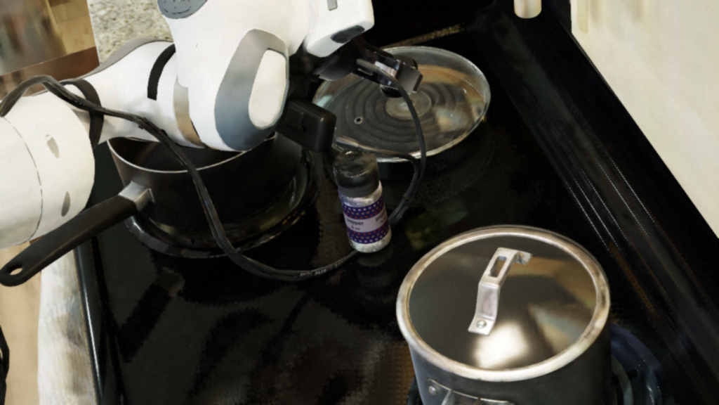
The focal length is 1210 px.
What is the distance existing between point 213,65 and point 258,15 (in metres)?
0.063

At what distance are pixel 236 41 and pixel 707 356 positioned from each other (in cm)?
50.5

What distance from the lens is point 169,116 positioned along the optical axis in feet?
3.607

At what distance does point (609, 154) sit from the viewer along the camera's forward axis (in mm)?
1266

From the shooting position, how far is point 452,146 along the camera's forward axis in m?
1.312

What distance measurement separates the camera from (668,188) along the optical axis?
1.170m

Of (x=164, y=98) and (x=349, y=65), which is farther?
(x=349, y=65)

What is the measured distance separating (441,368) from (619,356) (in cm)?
23.7

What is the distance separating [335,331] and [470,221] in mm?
195

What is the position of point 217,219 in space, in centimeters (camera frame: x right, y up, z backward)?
(-13.3, -1.5, -112.8)

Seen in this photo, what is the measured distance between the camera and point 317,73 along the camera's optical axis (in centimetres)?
121.4

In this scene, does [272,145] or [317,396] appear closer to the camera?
[317,396]

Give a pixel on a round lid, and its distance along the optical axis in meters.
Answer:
(488, 306), 0.976 meters

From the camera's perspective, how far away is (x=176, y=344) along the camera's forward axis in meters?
1.201

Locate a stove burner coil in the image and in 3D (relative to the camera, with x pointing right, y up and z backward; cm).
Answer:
[617, 370], at (23.2, -15.1, -108.4)

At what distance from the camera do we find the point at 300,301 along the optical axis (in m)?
1.220

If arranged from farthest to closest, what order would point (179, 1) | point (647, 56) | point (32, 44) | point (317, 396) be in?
point (32, 44)
point (317, 396)
point (179, 1)
point (647, 56)

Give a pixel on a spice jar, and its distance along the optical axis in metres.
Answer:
(368,228), 1.226 metres

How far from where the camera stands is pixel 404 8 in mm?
1558

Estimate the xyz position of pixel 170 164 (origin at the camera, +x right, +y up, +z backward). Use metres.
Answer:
(-0.217, 0.044, -1.384)
